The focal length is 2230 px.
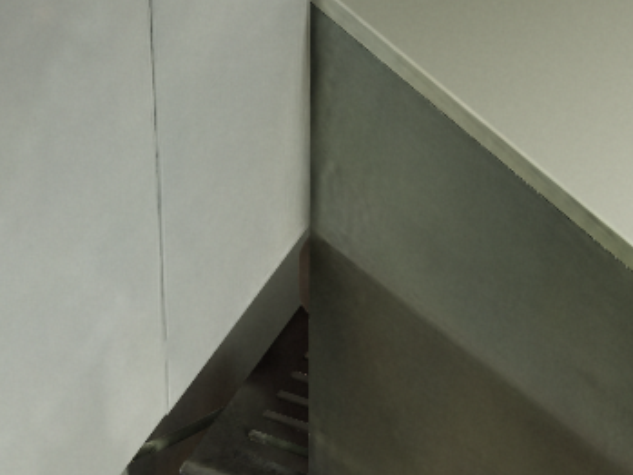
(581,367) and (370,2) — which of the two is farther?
(370,2)

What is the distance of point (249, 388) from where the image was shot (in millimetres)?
2845

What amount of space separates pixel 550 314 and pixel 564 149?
15.3 cm

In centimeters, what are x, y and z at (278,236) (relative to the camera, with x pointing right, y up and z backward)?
(-3.9, 0.1, -228.8)

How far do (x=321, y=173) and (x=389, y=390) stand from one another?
0.240 meters

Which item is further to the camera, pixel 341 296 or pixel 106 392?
pixel 341 296

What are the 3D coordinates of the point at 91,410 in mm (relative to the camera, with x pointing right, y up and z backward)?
(-198, -152, -1961)

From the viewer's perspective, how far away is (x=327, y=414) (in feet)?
8.142

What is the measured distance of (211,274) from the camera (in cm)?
214.2

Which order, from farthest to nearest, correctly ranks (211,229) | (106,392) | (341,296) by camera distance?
(341,296)
(211,229)
(106,392)

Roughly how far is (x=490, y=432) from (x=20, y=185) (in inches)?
25.54

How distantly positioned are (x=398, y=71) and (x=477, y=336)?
26.4 cm

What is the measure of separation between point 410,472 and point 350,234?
26.9 centimetres

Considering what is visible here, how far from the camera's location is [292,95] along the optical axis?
2.209 m

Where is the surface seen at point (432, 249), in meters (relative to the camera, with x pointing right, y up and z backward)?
(0.111, -0.011, -2.141)

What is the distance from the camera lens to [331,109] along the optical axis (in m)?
2.217

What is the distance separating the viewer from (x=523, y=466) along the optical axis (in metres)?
2.140

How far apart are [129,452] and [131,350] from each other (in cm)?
11.7

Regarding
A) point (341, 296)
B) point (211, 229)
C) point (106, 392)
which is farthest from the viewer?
point (341, 296)

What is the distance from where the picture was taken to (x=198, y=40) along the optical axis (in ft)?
6.405

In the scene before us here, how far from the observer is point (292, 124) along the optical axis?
223.3 centimetres

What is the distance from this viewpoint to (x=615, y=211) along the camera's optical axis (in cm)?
188.3

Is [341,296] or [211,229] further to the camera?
[341,296]
